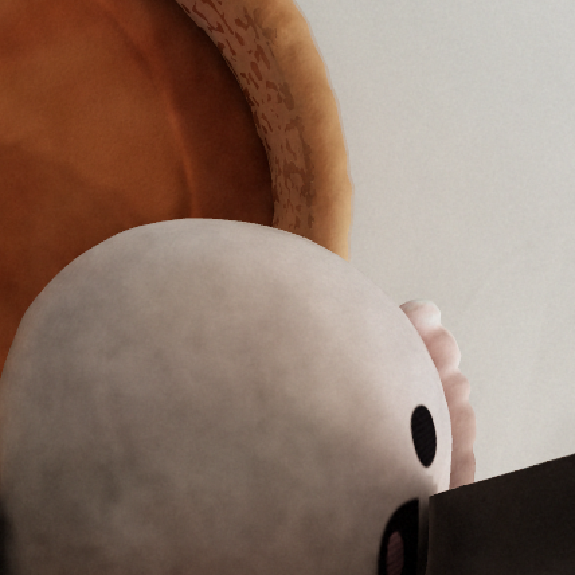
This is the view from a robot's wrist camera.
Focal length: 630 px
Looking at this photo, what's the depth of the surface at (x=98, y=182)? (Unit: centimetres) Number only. 21.8
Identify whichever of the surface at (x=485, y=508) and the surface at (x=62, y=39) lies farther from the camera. surface at (x=62, y=39)
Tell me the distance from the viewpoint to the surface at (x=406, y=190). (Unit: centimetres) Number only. 24.4
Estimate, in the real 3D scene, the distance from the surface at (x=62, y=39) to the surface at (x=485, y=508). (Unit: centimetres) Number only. 20.8
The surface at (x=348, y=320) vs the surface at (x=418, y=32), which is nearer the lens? surface at (x=348, y=320)
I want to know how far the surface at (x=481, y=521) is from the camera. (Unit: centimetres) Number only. 7.1
